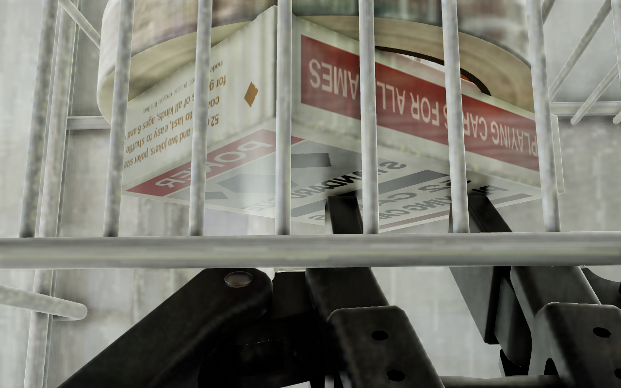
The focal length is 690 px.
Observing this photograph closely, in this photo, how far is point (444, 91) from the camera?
13.9 cm

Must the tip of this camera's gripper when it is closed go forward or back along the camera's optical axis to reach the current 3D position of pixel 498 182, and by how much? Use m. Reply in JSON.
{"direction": "back", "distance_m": 0.022}

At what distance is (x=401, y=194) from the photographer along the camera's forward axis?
6.35 inches

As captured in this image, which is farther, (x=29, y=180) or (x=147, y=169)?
(x=147, y=169)

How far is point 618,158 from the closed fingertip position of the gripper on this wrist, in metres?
0.094

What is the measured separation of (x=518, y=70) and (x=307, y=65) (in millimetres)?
48

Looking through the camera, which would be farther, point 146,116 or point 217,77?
point 146,116

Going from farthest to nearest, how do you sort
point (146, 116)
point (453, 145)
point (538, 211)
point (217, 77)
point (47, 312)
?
point (538, 211) > point (47, 312) > point (146, 116) > point (217, 77) > point (453, 145)

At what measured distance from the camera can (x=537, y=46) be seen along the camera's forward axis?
10.6 cm

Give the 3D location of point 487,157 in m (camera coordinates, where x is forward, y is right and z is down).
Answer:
(0.145, 0.037, -0.008)

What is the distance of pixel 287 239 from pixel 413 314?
5.03 inches

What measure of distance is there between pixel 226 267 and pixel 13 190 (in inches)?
6.30

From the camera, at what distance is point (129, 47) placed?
111 millimetres

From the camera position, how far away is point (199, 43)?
110 mm

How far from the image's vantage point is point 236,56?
0.120 m

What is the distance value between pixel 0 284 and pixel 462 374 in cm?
13.4

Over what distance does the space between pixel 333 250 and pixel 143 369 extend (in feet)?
0.104

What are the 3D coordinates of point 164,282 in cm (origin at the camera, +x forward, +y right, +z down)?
(22.6, -4.8, 2.9)

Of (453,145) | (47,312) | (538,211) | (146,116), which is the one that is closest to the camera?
(453,145)

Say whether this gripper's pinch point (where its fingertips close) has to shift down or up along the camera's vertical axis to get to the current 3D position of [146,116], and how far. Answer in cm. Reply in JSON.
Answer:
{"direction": "up", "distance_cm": 2.4}

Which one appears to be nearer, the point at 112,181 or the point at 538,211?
the point at 112,181

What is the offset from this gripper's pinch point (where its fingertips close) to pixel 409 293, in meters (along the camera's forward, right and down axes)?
(0.044, 0.009, 0.024)

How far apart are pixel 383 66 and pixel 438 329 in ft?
0.366

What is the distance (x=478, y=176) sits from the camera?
0.146 m

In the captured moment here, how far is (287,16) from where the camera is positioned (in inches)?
4.34

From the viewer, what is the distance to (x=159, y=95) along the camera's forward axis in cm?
14.2

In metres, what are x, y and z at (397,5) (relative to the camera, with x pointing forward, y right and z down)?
(0.118, 0.015, -0.032)
